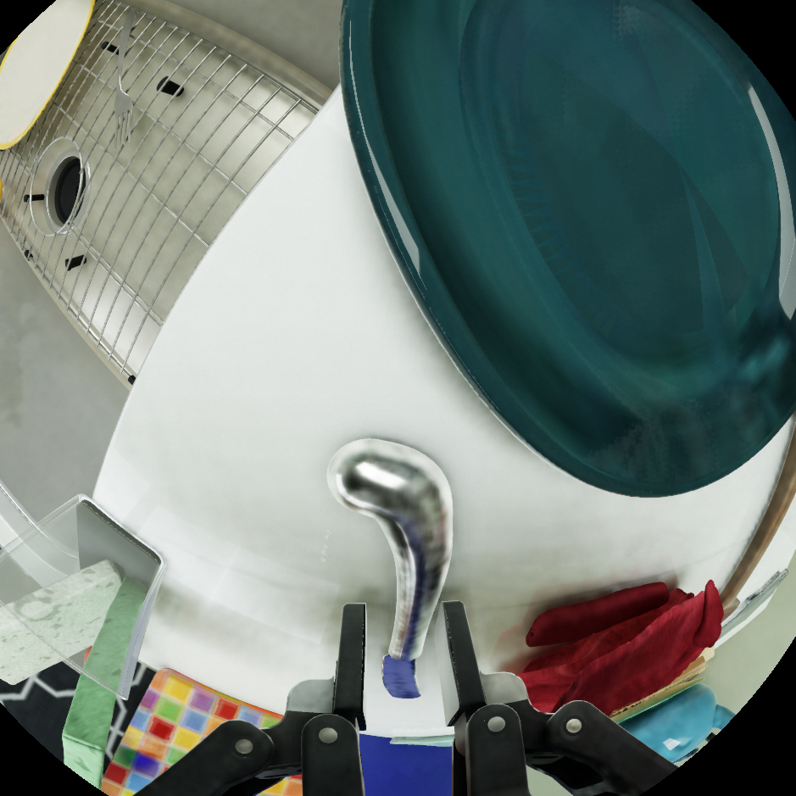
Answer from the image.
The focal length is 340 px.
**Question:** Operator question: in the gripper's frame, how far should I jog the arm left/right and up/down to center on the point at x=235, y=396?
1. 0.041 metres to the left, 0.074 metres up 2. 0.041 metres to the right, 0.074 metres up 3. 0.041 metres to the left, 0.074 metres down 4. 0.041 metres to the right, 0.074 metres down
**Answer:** 1

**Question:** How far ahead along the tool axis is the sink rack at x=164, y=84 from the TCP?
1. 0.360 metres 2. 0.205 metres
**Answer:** 2

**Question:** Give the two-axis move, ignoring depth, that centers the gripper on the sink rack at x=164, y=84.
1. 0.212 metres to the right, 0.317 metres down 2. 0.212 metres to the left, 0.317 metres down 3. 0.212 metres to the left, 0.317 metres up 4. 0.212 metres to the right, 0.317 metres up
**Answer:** 3

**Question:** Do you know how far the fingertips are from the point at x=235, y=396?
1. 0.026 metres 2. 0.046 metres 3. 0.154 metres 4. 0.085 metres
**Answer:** 4

